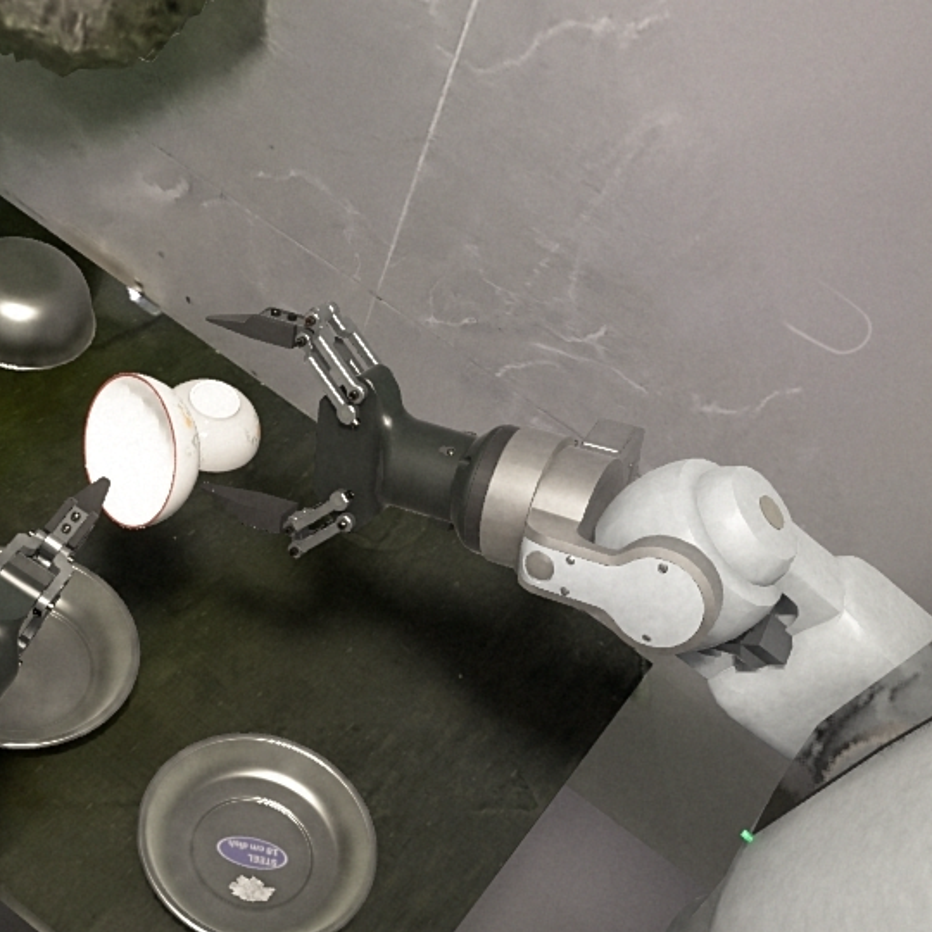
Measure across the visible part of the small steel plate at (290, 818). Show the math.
Physical span ≈ 16.2 cm
Opposite edges: (146, 787), (367, 897)
Span in pixels = √((367 - 146)² + (897 - 787)²) = 247 px
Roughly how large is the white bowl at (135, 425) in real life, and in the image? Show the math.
Physical span ≈ 8.5 cm
Opposite edges: (143, 374), (143, 527)
Span in pixels = 527 - 374 = 153 px
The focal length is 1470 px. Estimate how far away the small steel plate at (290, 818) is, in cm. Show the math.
Distance from the camera = focal length · physical span / span in pixels = 1470 · 16.2 / 247 = 96.4 cm
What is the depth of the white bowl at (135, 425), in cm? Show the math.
Distance from the camera = focal length · physical span / span in pixels = 1470 · 8.5 / 153 = 81.7 cm
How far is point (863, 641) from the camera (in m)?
0.741
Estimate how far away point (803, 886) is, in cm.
50.9
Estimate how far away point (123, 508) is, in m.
0.861
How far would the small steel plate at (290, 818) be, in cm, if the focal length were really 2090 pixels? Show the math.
Distance from the camera = focal length · physical span / span in pixels = 2090 · 16.2 / 247 = 137.1 cm
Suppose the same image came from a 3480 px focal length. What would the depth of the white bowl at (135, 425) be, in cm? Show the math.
Distance from the camera = focal length · physical span / span in pixels = 3480 · 8.5 / 153 = 193.3 cm
